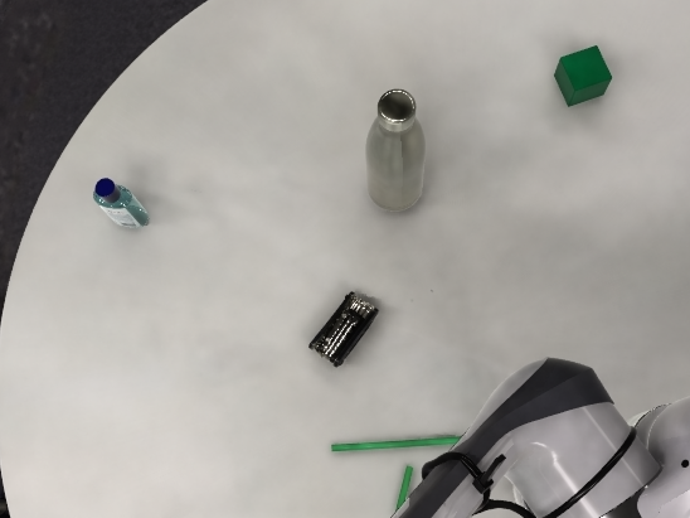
How wide is the green block where the fingers would close on it in centimetres?
Answer: around 6.6cm
What's the distance from my viewpoint to the bottle seen at [387, 165] in centimetres?
Answer: around 100.5cm
What depth does the camera see the small teal bottle seen at [124, 214] at in centimetres?
Answer: around 113.8cm
